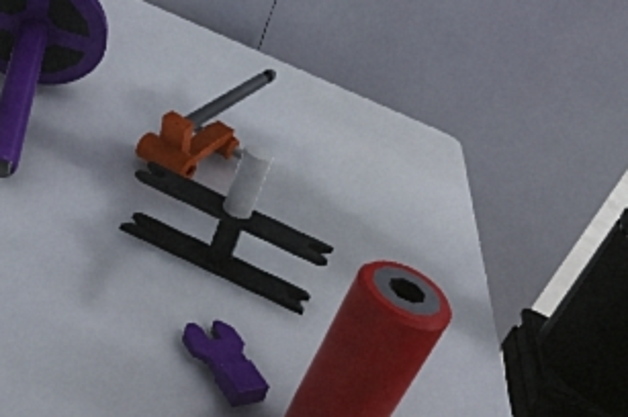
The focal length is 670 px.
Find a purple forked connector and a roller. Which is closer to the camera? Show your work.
Purple forked connector: at (215, 352), depth ~ 24.5 cm
Roller: at (387, 330), depth ~ 18.2 cm
Compare the depths: 18.2 < 24.5
Closer to the camera: roller
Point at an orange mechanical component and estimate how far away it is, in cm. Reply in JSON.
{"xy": [215, 137], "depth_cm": 37.3}
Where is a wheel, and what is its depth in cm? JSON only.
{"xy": [33, 3], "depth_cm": 33.5}
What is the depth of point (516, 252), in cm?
76.6
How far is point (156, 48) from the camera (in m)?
0.495
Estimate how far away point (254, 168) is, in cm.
26.9
